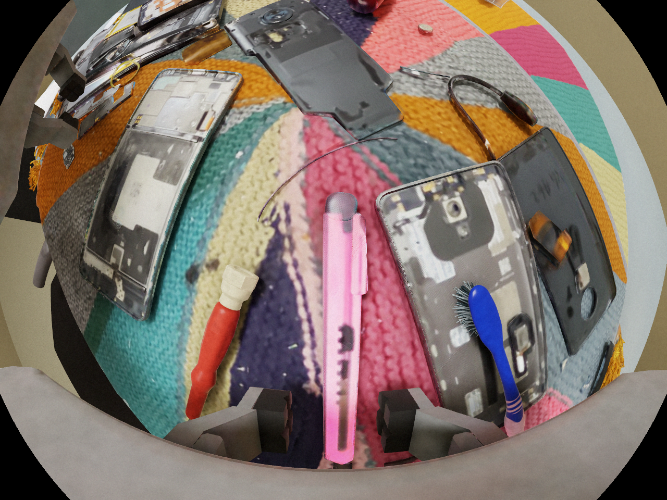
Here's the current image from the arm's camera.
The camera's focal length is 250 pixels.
The side-to-side move that centers the gripper on the black back cover at [545, 177] is 0.138m right.
The side-to-side move that centers the gripper on the pink utility knife at [336, 310] is 0.001m right.
The side-to-side move that centers the gripper on the phone chassis at [157, 191] is 0.096m left.
The side-to-side move that centers the gripper on the red screwdriver at [243, 286] is 0.038m left.
